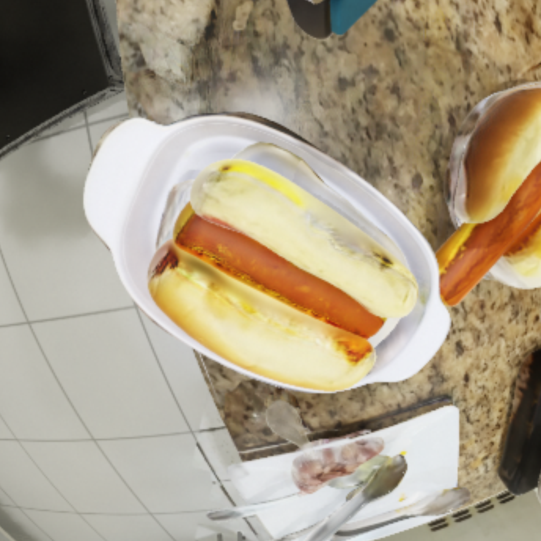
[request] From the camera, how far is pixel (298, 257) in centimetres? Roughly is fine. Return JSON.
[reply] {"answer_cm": 20}
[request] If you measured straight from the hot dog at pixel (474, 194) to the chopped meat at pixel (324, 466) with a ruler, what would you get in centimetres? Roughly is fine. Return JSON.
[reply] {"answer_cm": 26}
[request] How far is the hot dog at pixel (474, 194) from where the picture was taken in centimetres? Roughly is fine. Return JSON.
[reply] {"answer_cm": 21}
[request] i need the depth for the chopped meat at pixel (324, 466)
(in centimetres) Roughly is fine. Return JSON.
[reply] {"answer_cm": 32}
